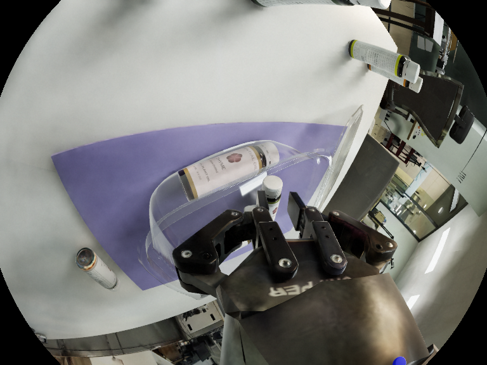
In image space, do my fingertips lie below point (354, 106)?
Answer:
yes
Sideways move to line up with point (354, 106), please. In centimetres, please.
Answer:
right by 12.7cm
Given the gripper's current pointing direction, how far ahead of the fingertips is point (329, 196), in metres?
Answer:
~0.218m
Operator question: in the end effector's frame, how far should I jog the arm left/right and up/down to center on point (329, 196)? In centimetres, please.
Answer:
right by 17.9cm, then down by 9.7cm
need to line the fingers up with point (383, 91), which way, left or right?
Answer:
right
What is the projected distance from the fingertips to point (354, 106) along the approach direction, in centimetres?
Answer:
~7.9cm
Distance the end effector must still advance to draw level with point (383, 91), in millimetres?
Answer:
~125mm
